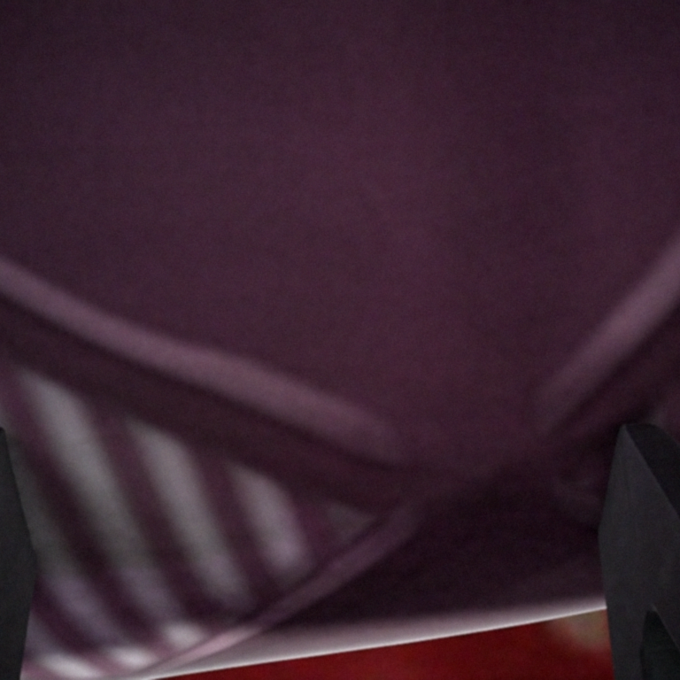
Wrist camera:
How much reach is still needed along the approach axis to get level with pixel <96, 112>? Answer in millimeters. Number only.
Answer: 5
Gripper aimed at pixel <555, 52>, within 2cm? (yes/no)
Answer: No.
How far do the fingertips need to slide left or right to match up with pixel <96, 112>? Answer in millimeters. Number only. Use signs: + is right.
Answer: -15
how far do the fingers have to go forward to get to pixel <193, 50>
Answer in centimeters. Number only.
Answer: 0.7
